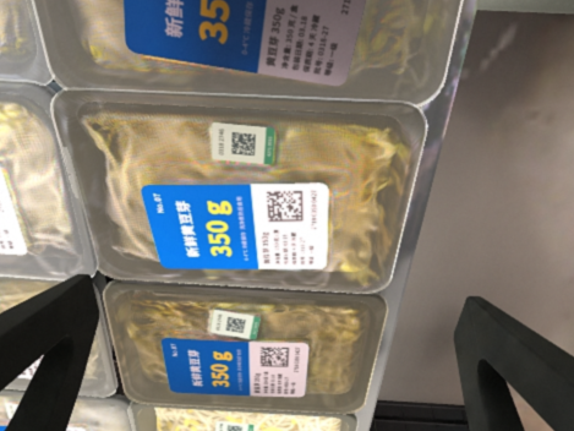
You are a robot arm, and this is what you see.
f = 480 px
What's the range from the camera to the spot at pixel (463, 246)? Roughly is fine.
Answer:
131 centimetres
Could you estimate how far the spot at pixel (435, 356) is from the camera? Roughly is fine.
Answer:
155 centimetres
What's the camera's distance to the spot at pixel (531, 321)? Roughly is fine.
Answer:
145 centimetres
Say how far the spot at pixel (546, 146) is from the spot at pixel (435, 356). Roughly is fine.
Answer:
75 centimetres
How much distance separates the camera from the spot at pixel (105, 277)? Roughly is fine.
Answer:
36 centimetres
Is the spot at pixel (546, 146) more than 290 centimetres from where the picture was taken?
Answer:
no
